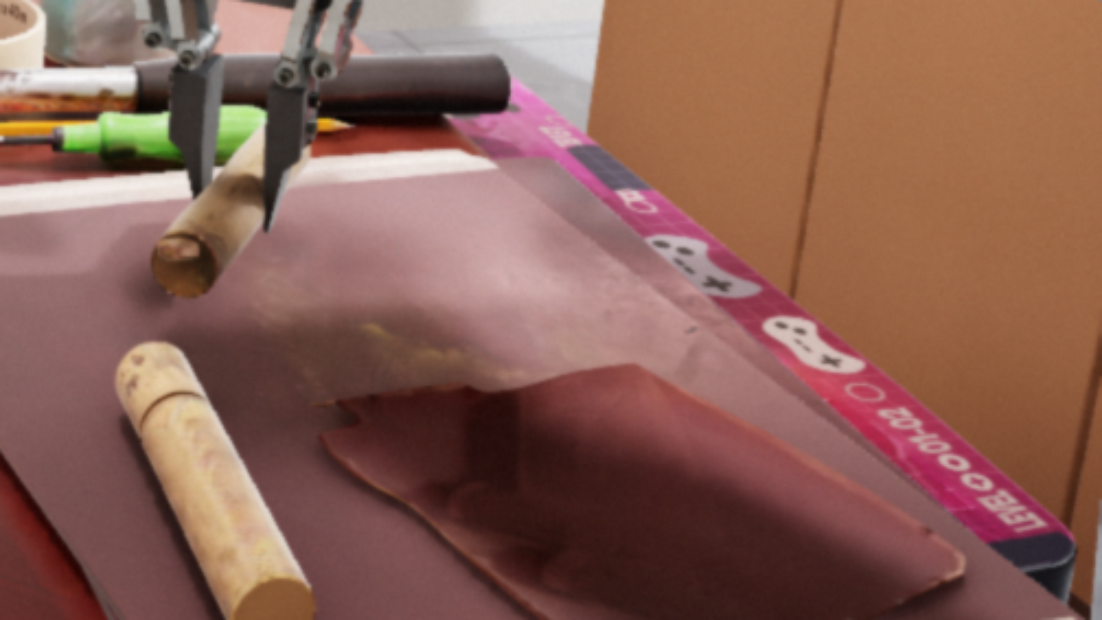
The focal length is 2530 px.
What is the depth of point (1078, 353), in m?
1.98
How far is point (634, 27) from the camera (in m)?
2.56
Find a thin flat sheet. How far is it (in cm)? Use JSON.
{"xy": [645, 520], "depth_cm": 75.0}
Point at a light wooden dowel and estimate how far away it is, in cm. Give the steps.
Pixel: (169, 410)
Endpoints: (177, 514), (251, 477)
Apparent span = √((251 − 177)² + (514 − 477)²) = 83 px
Physical span ≈ 2.3 cm
Depth = focal length × physical span ÷ apparent span = 2530 × 2.3 ÷ 83 = 70.1 cm
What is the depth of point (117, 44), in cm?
109.1
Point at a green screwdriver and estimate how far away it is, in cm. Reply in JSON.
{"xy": [143, 143], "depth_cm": 99.5}
